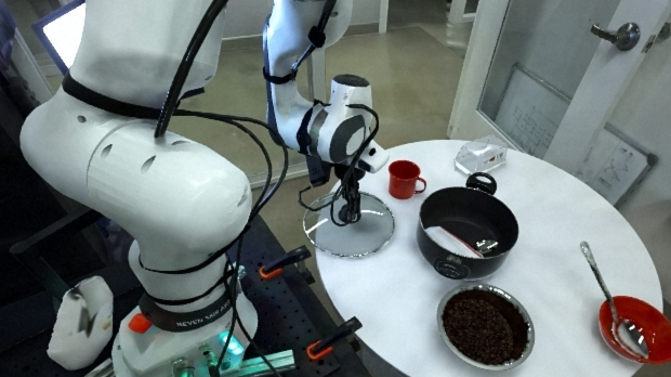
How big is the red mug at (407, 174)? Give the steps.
True span ~ 11.2 cm
Opposite edges: (407, 160), (407, 199)
Apparent span = 199 - 160 = 39 px
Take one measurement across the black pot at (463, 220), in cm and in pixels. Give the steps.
True span ~ 26.0 cm
Opposite edges: (421, 253), (510, 209)
Apparent span = sqrt((510 - 421)**2 + (253 - 209)**2) = 99 px
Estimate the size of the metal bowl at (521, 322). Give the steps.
True span ~ 19.9 cm
Opposite edges: (449, 290), (522, 362)
Apparent span = sqrt((522 - 449)**2 + (362 - 290)**2) = 103 px
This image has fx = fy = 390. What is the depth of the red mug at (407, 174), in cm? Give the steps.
Distance = focal length * true span / apparent span = 390 * 11.2 / 39 = 112.0 cm
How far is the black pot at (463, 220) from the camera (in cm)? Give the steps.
Distance = focal length * true span / apparent span = 390 * 26.0 / 99 = 102.4 cm
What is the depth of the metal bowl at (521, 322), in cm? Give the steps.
Distance = focal length * true span / apparent span = 390 * 19.9 / 103 = 75.3 cm
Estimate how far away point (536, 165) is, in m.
1.292
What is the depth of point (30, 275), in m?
1.487
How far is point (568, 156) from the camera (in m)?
1.760
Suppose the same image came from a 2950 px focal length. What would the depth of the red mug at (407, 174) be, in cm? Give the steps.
Distance = focal length * true span / apparent span = 2950 * 11.2 / 39 = 847.2 cm
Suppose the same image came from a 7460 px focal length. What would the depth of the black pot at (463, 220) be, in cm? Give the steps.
Distance = focal length * true span / apparent span = 7460 * 26.0 / 99 = 1959.2 cm
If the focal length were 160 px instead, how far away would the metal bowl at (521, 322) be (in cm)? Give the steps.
Distance = focal length * true span / apparent span = 160 * 19.9 / 103 = 30.9 cm
